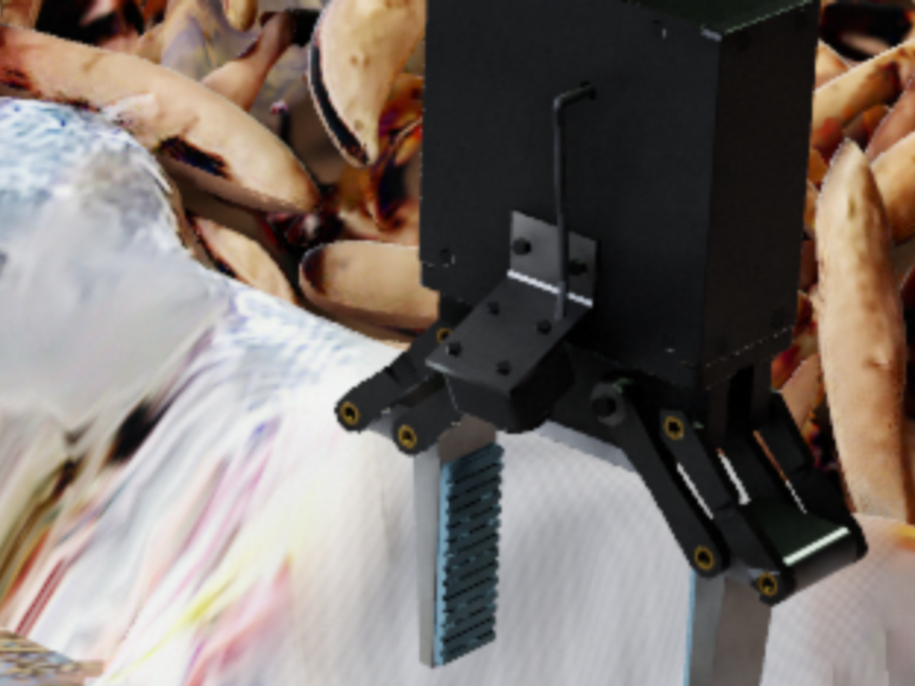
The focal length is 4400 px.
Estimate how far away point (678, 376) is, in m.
1.09
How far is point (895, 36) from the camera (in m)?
1.49
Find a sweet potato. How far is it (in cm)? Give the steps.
Pixel: (857, 247)
Opposite edges: (818, 332), (905, 330)
Size in pixels = √((905 - 818)² + (332 - 330)²) = 87 px
True size ≈ 2.7 cm
Depth = focal length × true size / size in pixels = 4400 × 2.7 / 87 = 136.6 cm
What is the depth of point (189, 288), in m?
1.35
